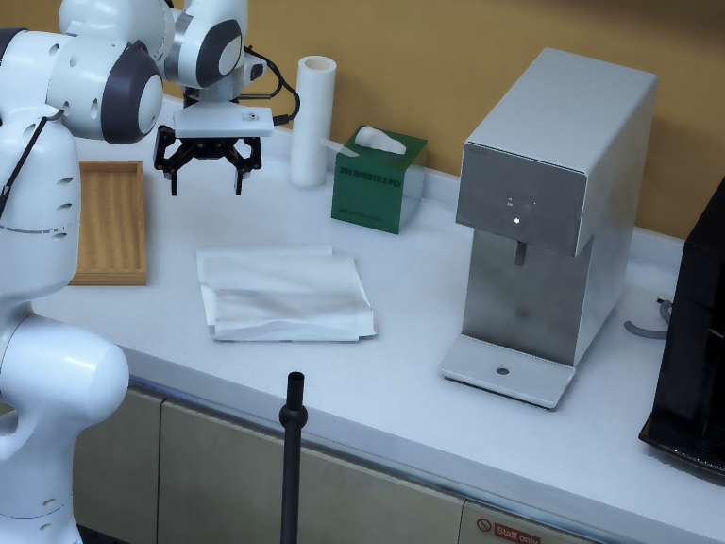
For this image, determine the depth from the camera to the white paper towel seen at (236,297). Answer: about 10.0 ft
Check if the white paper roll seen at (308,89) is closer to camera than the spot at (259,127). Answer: no
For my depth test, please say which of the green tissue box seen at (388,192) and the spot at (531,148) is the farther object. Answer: the green tissue box seen at (388,192)
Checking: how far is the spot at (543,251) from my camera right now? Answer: about 9.4 ft
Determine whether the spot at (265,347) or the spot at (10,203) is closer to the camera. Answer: the spot at (10,203)
